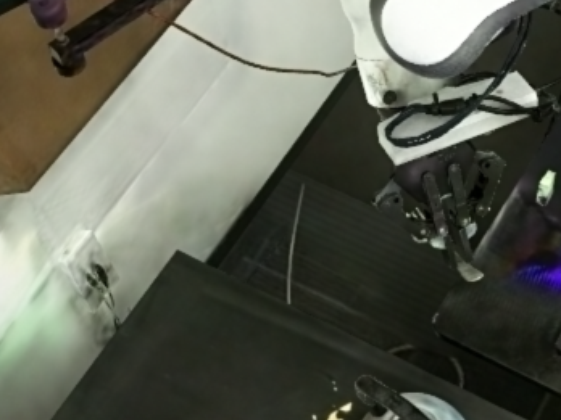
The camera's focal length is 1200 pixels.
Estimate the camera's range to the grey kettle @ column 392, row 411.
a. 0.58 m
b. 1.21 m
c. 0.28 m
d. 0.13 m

b. 1.21 m

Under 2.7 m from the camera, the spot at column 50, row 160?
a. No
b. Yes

b. Yes

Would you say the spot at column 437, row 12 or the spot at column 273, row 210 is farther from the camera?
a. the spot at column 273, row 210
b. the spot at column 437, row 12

a. the spot at column 273, row 210

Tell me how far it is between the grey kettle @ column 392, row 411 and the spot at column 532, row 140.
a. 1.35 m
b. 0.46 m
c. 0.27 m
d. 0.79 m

a. 1.35 m

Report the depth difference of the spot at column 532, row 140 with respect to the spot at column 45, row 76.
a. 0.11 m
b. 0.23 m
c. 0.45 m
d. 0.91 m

d. 0.91 m

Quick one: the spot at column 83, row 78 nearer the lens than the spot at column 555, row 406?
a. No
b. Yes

b. Yes

